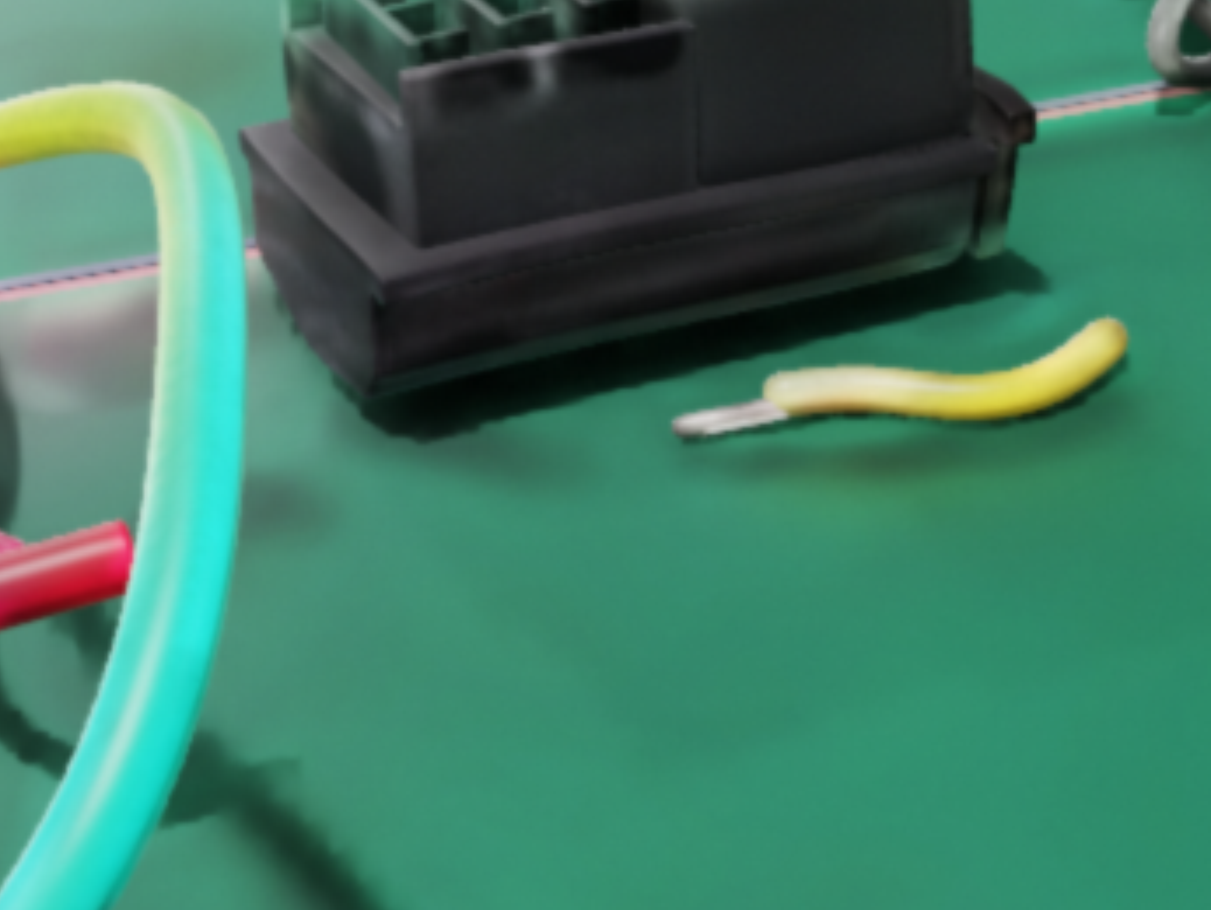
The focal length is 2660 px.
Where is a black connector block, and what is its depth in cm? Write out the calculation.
Position in the image: (519, 71)
Edge pixels: (252, 201), (972, 35)
Apparent span = sqrt((972 - 252)^2 + (201 - 35)^2) = 739 px
Physical span: about 9.9 cm
Depth = focal length * physical span / apparent span = 2660 * 9.9 / 739 = 35.6 cm
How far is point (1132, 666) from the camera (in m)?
0.31
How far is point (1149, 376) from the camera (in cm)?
36.2
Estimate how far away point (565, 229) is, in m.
0.34
